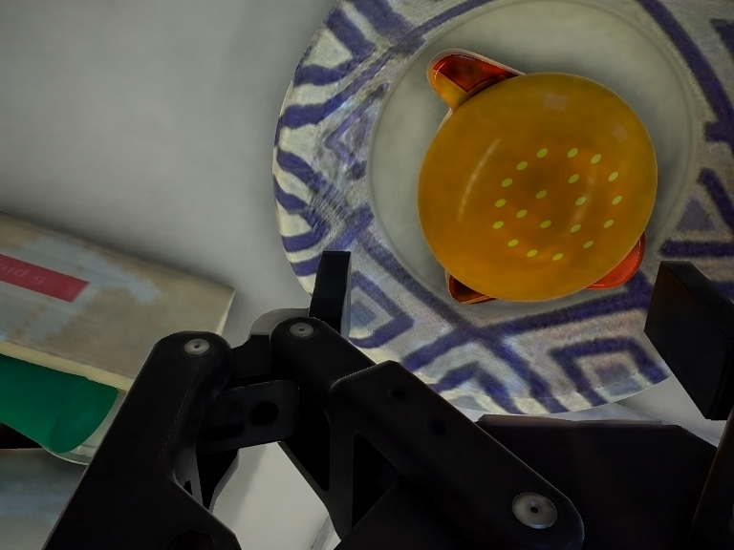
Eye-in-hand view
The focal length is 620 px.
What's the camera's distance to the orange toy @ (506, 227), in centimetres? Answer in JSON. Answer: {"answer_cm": 17.8}
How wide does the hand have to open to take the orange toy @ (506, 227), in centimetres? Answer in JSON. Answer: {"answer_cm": 6.9}
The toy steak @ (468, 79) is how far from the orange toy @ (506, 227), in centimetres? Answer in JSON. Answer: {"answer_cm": 4.3}
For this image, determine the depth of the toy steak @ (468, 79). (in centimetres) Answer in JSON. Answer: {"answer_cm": 17.7}
